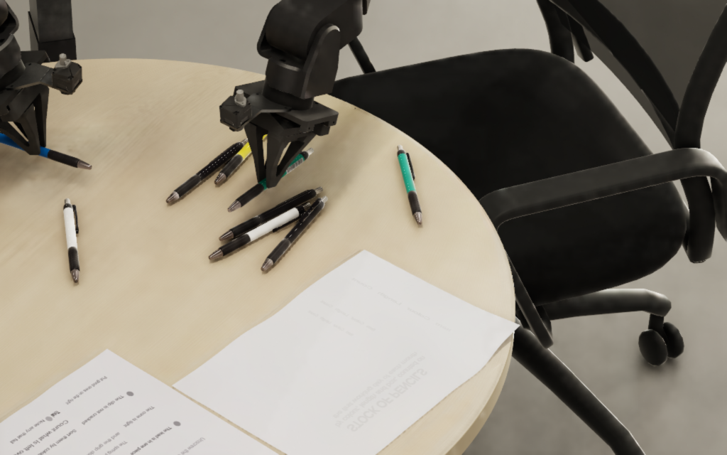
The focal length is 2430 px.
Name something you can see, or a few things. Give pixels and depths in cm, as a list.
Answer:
- black writing instrument (238, 146): 277.4 cm
- green writing instrument (262, 185): 266.6 cm
- white writing utensil (287, 216): 267.4 cm
- white paper sheet (309, 394): 245.7 cm
- green writing utensil (406, 157): 276.6 cm

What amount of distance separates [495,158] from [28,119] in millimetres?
796

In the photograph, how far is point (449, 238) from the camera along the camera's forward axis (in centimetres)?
266.6

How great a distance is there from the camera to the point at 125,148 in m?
2.783

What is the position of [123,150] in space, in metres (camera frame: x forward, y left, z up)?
(2.780, 0.274, 0.088)

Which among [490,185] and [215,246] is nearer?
[215,246]

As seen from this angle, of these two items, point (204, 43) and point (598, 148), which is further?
point (204, 43)

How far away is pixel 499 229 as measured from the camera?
3.126m

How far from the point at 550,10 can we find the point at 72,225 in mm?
1031

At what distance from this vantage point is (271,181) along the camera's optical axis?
266.4cm

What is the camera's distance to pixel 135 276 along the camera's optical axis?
2.602m

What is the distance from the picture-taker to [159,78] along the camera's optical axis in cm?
289.6

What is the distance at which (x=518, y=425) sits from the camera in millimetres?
3523

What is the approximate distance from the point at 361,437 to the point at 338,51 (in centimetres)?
44.6

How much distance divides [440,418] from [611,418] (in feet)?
3.102

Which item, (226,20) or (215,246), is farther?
(226,20)

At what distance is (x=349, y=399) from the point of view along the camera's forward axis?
2.452 meters

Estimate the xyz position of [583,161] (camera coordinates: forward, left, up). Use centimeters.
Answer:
(324.9, -29.4, 8.9)
